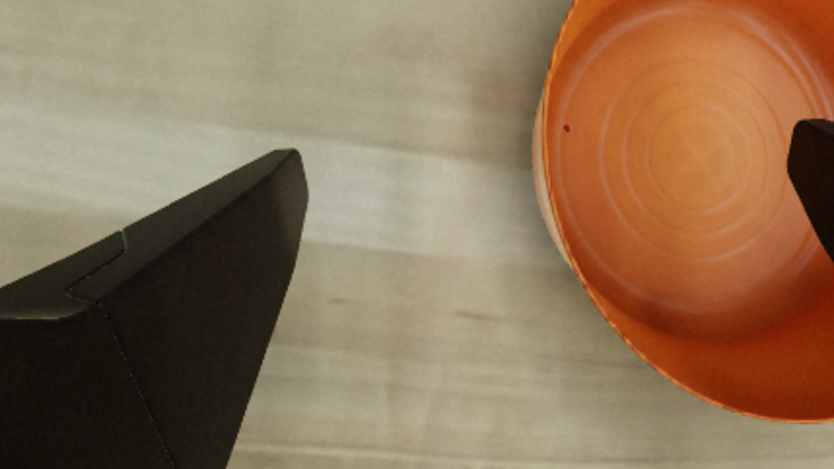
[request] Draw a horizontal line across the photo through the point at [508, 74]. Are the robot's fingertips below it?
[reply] yes
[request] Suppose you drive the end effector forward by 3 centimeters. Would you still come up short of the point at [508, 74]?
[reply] yes
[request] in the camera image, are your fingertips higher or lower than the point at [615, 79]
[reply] lower
